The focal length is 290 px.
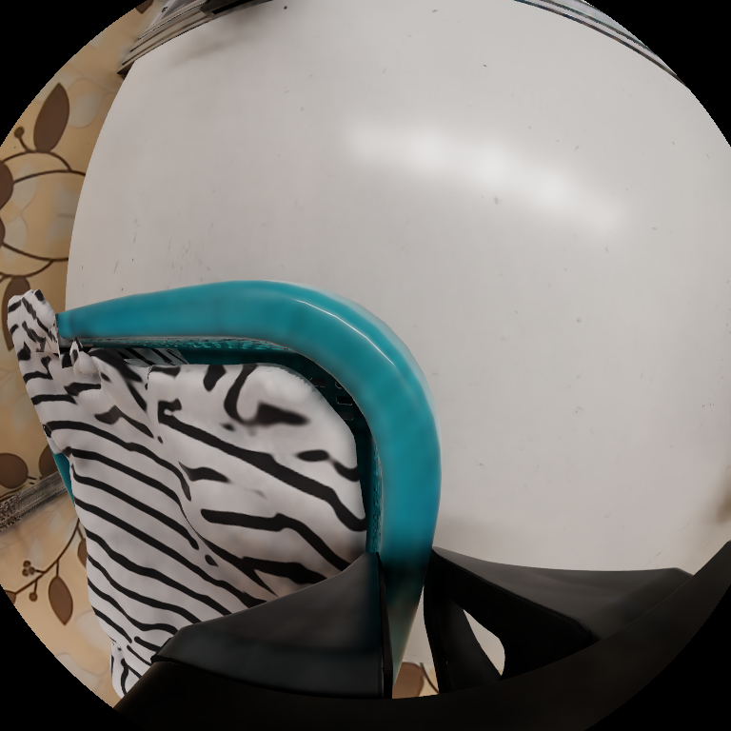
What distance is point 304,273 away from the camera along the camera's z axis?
167 mm

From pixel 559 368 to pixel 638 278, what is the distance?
0.267 ft

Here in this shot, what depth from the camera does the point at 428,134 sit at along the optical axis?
131 millimetres

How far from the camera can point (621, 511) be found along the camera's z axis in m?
0.15

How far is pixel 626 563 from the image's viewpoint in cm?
15.1

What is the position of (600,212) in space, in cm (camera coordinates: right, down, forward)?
(13.8, -9.0, 11.7)

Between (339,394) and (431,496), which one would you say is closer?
(431,496)

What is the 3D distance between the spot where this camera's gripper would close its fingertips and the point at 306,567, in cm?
3.3

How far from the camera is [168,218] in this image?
0.18 metres

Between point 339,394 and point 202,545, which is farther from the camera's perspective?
point 339,394

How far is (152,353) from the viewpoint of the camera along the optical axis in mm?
135

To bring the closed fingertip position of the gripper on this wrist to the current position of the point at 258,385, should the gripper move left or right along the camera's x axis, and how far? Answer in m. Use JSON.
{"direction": "left", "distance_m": 0.037}

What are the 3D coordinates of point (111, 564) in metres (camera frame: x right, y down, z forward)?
(-0.146, 0.115, 0.095)

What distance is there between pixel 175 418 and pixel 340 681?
11.0 cm

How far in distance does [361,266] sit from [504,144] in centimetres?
11.6

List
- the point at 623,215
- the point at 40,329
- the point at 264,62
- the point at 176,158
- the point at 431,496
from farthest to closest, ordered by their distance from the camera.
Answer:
the point at 176,158, the point at 264,62, the point at 623,215, the point at 40,329, the point at 431,496

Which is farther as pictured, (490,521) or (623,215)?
(490,521)

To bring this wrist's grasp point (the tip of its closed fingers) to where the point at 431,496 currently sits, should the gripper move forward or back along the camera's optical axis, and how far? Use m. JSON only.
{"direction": "back", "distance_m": 0.025}

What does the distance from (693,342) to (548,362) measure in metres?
0.13

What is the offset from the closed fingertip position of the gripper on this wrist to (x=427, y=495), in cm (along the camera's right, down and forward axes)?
(0.1, -4.0, -2.6)

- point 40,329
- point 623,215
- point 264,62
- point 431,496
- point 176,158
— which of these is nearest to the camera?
point 431,496

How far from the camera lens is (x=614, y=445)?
14.1 cm

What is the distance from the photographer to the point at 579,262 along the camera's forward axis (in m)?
0.13

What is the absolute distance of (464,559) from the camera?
0.06 meters

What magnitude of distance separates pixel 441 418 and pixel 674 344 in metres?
0.17

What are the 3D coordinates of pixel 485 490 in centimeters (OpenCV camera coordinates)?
(7.9, 8.2, 16.9)

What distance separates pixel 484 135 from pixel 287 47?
0.18 metres
